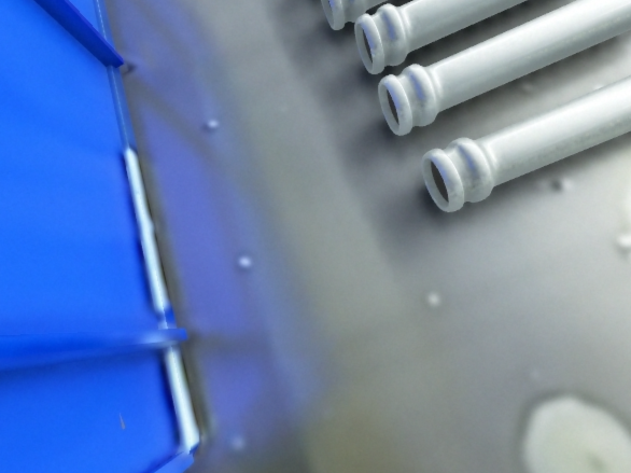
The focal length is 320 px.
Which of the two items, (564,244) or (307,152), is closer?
(564,244)

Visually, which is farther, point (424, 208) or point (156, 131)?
point (156, 131)

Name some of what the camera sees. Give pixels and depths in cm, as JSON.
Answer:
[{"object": "silver rod", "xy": [480, 1], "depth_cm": 7.9}]

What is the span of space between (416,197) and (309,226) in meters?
0.028

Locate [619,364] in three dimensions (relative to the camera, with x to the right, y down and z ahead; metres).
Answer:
(0.060, 0.025, 0.062)

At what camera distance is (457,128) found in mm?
82

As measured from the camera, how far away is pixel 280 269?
0.083 m

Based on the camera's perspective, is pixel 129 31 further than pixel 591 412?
Yes

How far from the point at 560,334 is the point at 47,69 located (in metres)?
0.135

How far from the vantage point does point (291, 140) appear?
93mm

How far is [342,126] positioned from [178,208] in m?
0.054

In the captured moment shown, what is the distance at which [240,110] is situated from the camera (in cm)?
10.0

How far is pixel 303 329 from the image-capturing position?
0.254 feet

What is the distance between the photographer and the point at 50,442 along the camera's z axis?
4.7 centimetres

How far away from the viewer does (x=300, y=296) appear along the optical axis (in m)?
0.080

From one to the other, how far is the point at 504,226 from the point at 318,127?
0.182 feet

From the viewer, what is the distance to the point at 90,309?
6.3 centimetres

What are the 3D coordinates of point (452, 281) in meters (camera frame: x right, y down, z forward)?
(0.032, 0.010, 0.073)
